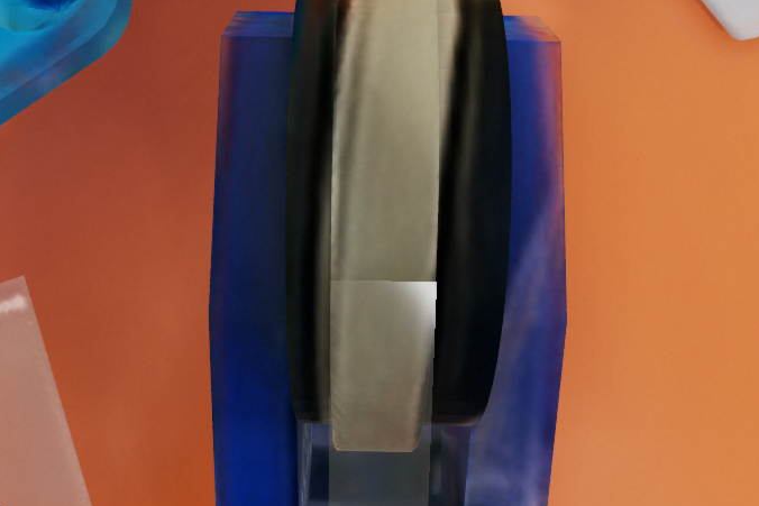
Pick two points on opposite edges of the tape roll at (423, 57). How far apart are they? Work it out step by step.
Actual size ≈ 2.7 cm
Edges: (285, 178), (511, 182)
Size in the image = sqrt((511 - 285)^2 + (182 - 178)^2) = 226 px
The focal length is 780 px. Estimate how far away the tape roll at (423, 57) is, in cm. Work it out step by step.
Depth = focal length * actual size / size in the image = 780 * 2.7 / 226 = 9.3 cm
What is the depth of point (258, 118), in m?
0.126
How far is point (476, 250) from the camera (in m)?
0.094
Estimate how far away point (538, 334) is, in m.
0.122
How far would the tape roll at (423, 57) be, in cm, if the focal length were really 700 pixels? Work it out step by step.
Depth = focal length * actual size / size in the image = 700 * 2.7 / 226 = 8.4 cm
